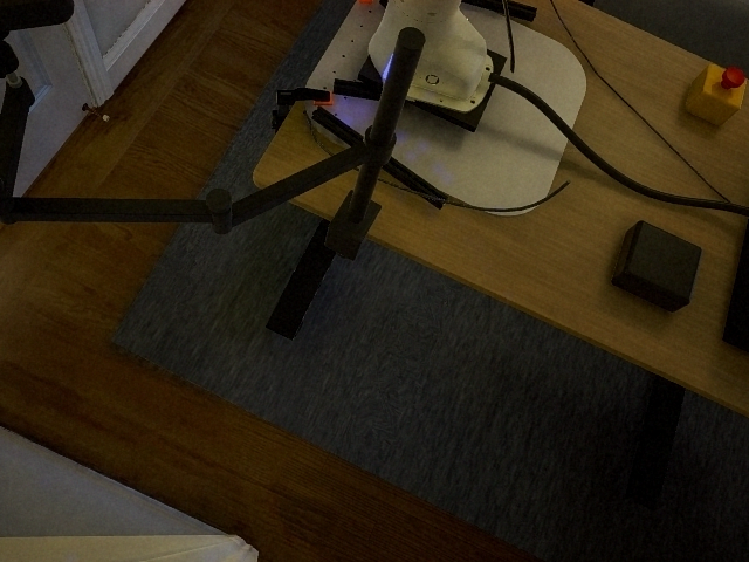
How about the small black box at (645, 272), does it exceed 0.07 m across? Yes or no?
yes
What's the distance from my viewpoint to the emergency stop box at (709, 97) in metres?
1.218 m
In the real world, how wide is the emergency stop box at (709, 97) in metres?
0.097 m
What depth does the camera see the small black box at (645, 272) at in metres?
1.063 m
